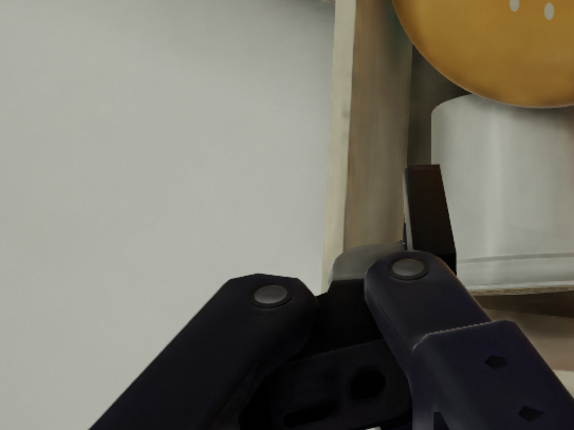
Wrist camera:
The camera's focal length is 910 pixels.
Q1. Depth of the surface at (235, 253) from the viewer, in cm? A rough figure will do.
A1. 26 centimeters

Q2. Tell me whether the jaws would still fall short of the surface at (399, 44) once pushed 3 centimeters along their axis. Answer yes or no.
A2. yes

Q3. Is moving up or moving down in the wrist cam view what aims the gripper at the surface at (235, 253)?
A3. down

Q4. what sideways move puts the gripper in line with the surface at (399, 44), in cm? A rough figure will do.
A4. 3 centimeters to the left

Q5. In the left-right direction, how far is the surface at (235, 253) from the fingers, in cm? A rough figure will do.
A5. 7 centimeters to the left

